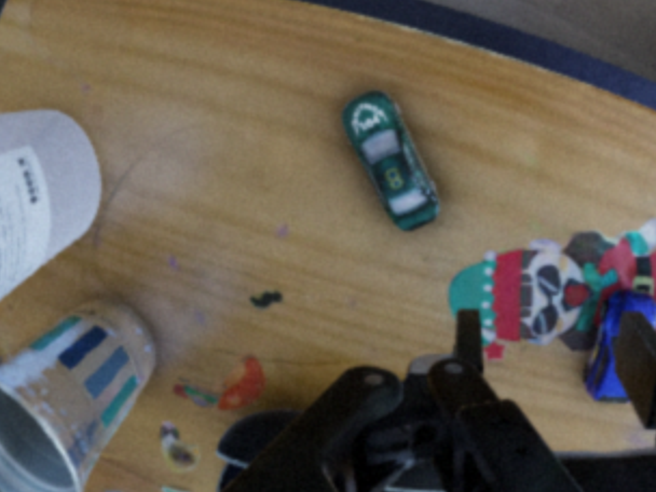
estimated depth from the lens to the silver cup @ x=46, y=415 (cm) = 23.2
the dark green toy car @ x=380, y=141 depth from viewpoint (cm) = 25.5
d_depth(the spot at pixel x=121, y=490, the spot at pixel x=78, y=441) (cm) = 16.9
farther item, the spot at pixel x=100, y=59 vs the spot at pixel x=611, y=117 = spot at pixel x=100, y=59
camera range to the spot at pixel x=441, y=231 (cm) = 27.9
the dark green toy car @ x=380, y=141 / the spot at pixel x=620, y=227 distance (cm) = 13.5
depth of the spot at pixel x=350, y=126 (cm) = 25.8
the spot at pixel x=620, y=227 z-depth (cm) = 25.4
